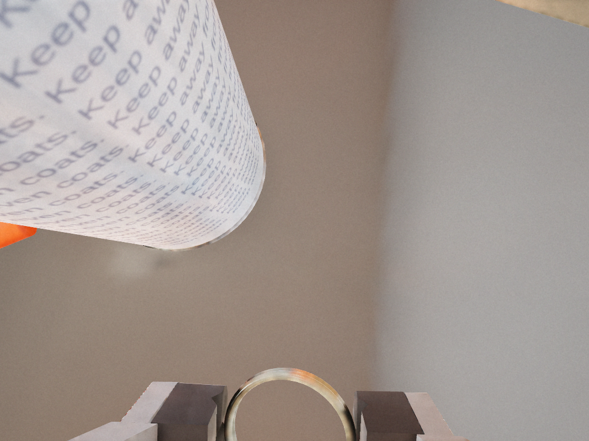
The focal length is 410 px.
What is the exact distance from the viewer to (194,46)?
4.8 centimetres

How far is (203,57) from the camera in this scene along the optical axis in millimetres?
51

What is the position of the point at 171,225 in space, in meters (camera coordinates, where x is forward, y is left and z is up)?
(0.081, 0.024, -0.001)

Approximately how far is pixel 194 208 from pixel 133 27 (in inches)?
1.82

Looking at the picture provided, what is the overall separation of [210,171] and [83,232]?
0.023m

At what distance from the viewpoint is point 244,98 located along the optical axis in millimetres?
84

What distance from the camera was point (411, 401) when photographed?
0.077m

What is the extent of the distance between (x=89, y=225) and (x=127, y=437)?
3.3cm

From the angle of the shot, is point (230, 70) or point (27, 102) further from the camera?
point (230, 70)

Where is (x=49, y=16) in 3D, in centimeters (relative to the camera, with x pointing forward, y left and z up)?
(2.8, 1.6, 1.3)

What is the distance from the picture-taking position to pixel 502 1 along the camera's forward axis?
0.406 feet

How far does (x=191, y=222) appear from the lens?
0.087m

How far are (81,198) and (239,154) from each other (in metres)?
0.038

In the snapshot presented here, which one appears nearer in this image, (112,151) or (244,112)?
(112,151)

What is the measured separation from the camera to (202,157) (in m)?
0.065

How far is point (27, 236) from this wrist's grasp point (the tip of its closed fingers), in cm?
8.6

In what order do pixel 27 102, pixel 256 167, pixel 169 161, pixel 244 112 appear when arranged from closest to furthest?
pixel 27 102, pixel 169 161, pixel 244 112, pixel 256 167

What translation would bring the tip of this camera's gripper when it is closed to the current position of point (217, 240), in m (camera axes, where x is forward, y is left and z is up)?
(0.031, 0.021, 0.036)

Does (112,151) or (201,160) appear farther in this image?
(201,160)

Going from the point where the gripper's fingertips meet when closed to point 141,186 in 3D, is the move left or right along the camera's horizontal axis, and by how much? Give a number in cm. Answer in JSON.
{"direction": "left", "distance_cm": 2.0}

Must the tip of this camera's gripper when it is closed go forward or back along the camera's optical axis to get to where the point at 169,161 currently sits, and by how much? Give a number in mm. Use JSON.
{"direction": "back", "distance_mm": 31}

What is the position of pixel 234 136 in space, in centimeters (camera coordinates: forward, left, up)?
(7.6, 1.1, 1.5)

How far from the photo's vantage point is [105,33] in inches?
1.29

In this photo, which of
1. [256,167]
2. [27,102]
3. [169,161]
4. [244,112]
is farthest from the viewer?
[256,167]

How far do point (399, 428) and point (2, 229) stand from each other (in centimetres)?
10.9

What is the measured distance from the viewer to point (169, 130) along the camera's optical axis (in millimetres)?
51

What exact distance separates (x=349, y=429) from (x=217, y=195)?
0.052 metres
